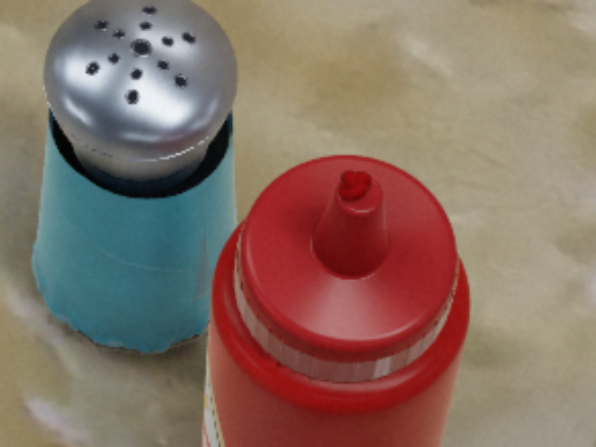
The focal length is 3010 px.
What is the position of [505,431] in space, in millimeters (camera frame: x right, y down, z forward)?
(45, 45, 650)

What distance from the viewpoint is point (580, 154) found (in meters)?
0.684

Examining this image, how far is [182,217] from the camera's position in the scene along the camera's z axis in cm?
60.8

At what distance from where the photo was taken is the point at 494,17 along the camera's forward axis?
0.700 metres

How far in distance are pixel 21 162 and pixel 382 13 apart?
0.302 ft

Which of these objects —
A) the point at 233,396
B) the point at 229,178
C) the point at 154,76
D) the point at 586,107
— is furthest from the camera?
the point at 586,107

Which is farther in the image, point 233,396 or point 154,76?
point 154,76

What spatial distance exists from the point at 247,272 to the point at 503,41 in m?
0.194

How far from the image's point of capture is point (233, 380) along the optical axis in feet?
1.768

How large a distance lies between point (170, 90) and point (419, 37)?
5.07 inches

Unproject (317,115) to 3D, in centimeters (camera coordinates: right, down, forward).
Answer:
(0.4, -2.5, 68.5)

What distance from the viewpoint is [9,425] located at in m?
0.645

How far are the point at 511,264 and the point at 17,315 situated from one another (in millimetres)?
110

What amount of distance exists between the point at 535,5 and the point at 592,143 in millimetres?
39

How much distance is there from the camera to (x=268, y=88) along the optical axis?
0.688 m

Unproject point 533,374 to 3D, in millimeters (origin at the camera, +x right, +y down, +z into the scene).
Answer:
(51, 33, 657)

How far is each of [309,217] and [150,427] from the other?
0.451 feet

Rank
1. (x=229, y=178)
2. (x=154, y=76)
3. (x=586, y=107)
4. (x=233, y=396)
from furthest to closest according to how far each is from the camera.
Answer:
(x=586, y=107)
(x=229, y=178)
(x=154, y=76)
(x=233, y=396)

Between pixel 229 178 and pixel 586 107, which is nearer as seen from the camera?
pixel 229 178

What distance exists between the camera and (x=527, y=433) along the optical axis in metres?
0.650

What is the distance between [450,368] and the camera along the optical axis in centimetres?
53.6

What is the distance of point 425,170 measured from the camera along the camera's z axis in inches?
26.77
